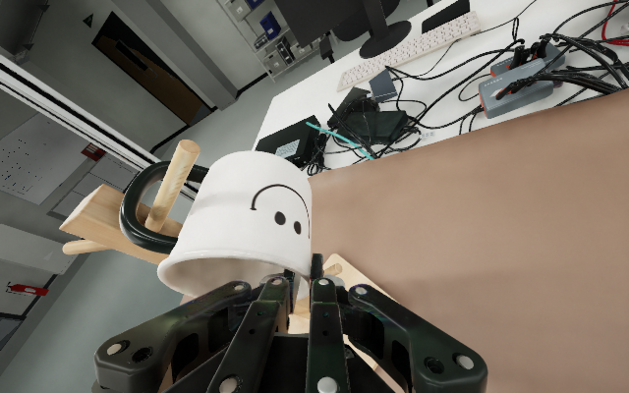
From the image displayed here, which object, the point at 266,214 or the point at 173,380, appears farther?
the point at 266,214

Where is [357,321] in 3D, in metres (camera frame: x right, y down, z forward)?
(0.020, 0.059, 0.104)

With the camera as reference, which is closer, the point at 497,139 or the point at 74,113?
the point at 497,139

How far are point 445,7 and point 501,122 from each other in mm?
626

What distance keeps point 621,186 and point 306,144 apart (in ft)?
1.823

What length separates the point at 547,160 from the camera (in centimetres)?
32.3

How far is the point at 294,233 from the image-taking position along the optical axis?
137 mm

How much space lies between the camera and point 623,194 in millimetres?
262

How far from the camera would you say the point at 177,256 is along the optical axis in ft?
0.364

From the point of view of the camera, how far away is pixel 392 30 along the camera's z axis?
0.835 m

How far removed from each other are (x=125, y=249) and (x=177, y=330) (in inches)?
4.02

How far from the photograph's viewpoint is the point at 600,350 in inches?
8.31

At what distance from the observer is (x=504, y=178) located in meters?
0.341

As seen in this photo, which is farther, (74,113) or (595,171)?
(74,113)

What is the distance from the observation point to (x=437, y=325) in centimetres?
28.5

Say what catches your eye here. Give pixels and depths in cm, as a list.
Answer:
- desk keyboard (376, 65): 75.4 cm

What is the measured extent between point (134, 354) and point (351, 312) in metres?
0.082

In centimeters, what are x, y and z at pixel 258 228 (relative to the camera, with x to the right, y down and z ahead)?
(-3.1, 1.8, 12.3)
